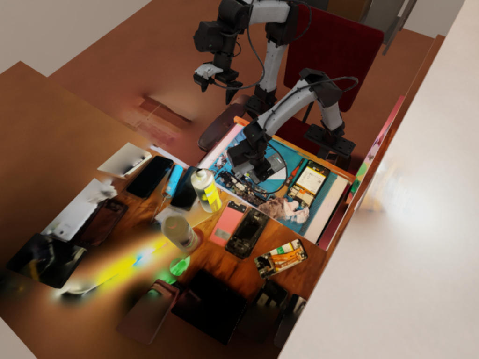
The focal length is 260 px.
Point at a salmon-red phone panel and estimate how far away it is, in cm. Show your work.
Position in the image: (228, 226)
Edges: (215, 244), (238, 203)
Size in the image = √((238 − 215)² + (244 − 203)²) = 47 px
True size ≈ 16.1 cm
Depth = focal length × true size / size in the image = 260 × 16.1 / 47 = 89.1 cm
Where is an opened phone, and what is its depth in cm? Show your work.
Position in the image: (317, 174)
Edges: (297, 177), (318, 190)
Size in the image = √((318 − 297)² + (190 − 177)²) = 25 px
True size ≈ 9.7 cm
Depth = focal length × true size / size in the image = 260 × 9.7 / 25 = 100.9 cm
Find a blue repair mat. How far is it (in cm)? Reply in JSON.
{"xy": [331, 178], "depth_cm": 107.5}
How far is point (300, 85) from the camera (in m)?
0.756
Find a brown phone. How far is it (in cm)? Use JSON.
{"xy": [94, 233], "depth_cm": 89.5}
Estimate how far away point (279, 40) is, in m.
0.905
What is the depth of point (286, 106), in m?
0.768
